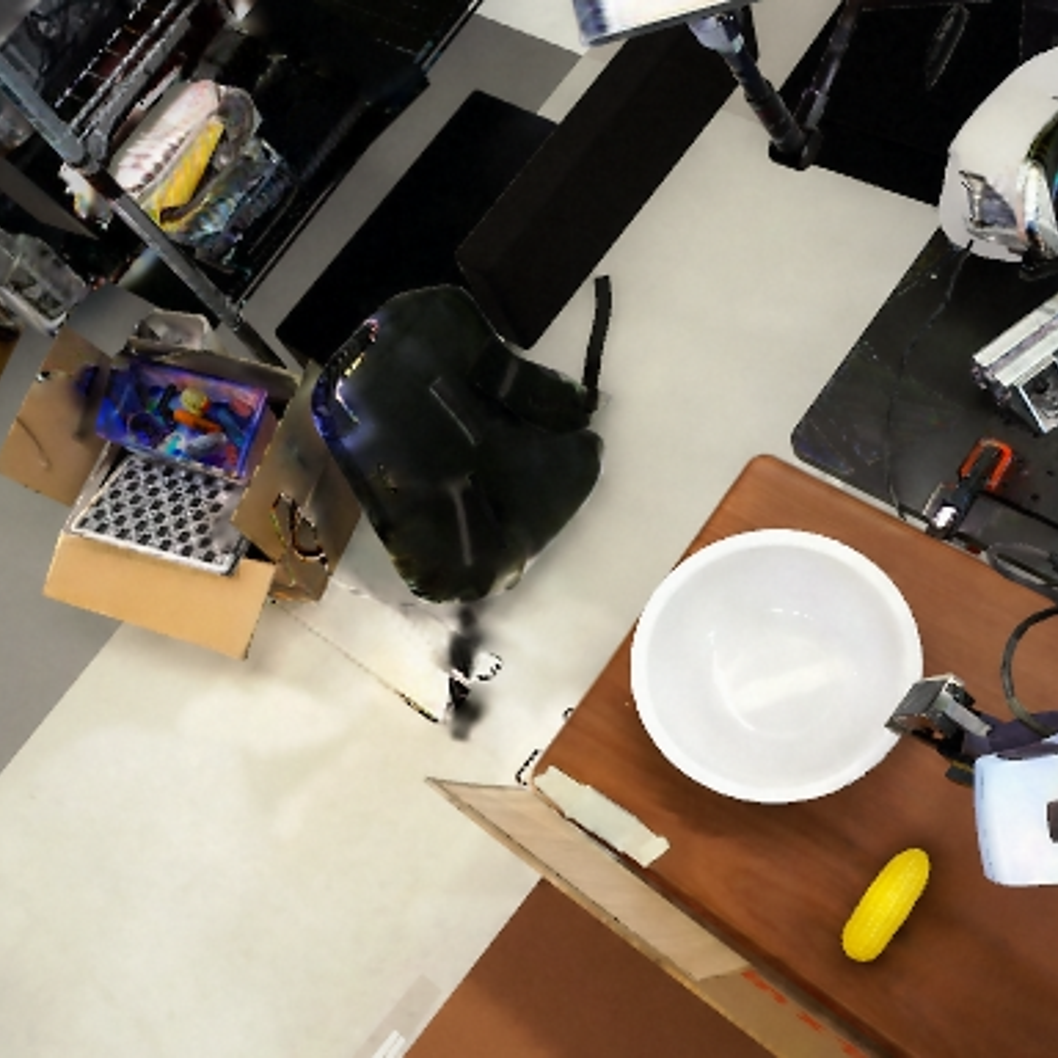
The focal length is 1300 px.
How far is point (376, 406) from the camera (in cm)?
172.7
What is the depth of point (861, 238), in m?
2.038
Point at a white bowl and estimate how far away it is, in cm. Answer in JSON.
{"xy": [778, 706], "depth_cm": 100.5}
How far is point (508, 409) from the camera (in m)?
1.887
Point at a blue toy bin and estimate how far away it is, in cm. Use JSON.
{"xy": [128, 398], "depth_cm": 211.8}
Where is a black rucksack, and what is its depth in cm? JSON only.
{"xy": [458, 533], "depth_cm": 184.8}
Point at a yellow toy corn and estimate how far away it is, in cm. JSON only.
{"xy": [880, 927], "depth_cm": 89.8}
